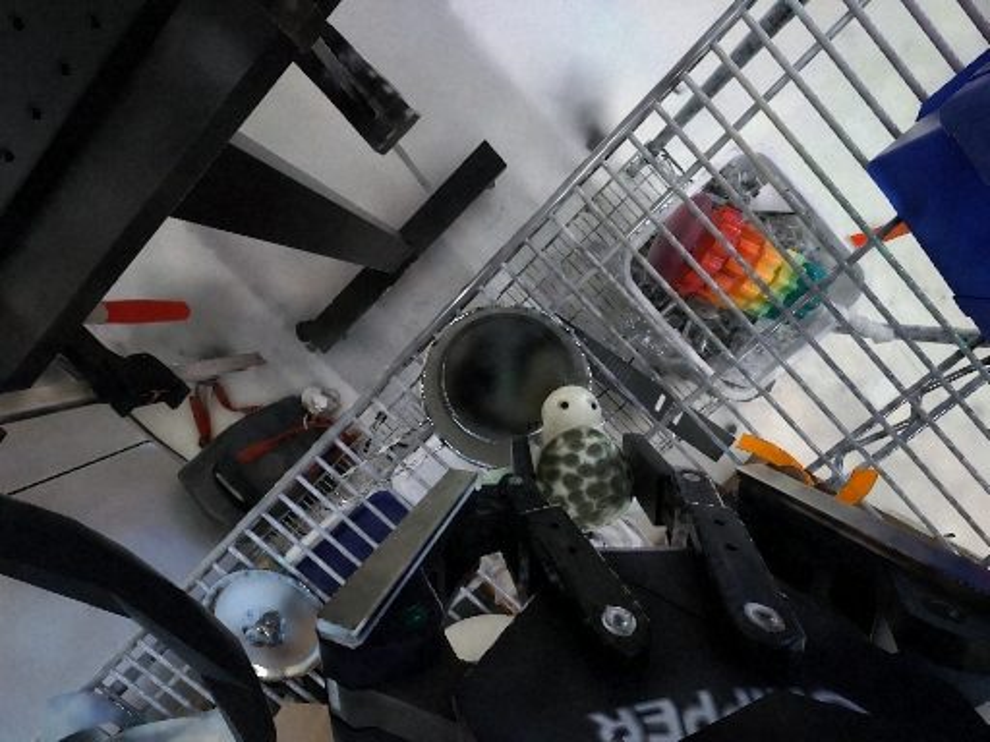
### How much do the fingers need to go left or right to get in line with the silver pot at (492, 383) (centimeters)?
left: 3.9

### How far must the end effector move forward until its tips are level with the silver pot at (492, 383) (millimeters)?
68

